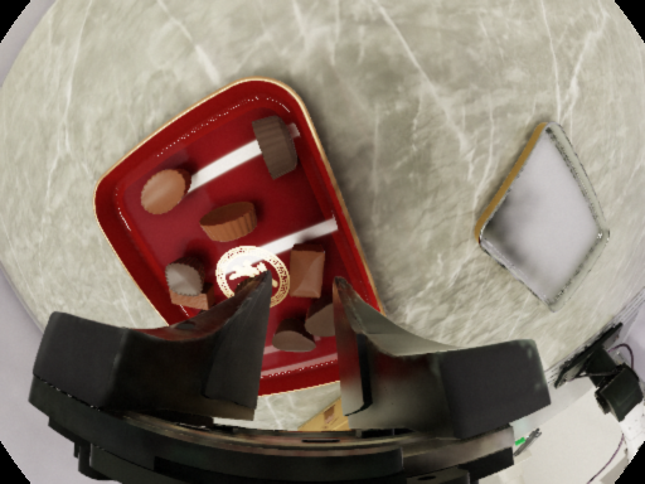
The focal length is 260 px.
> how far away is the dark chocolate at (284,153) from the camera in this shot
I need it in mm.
Approximately 129 millimetres.
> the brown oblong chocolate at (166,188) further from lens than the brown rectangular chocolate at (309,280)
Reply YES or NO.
NO.
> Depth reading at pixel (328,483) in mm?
Approximately 20 millimetres.
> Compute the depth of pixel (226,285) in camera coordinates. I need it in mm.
Approximately 188 millimetres.
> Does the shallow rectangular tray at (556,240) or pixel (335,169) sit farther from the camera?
The shallow rectangular tray at (556,240).
